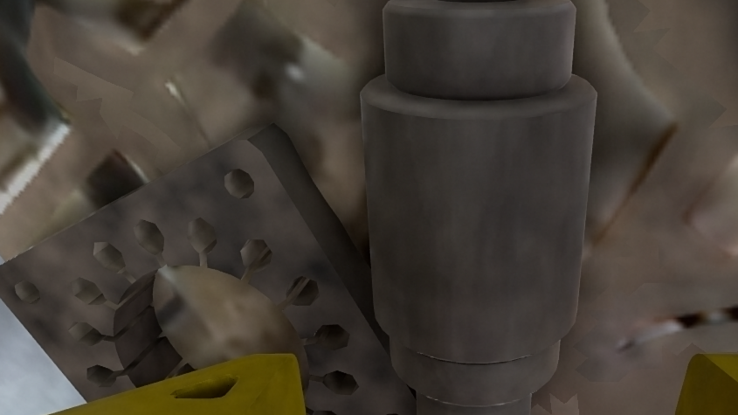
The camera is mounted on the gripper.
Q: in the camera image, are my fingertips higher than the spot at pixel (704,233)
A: No.
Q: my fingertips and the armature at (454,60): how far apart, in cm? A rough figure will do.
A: About 4 cm from the armature at (454,60).
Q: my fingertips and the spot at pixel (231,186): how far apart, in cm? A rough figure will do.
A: About 6 cm from the spot at pixel (231,186).
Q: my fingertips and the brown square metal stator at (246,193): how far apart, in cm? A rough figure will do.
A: About 6 cm from the brown square metal stator at (246,193).
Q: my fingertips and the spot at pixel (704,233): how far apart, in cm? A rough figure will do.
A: About 6 cm from the spot at pixel (704,233).
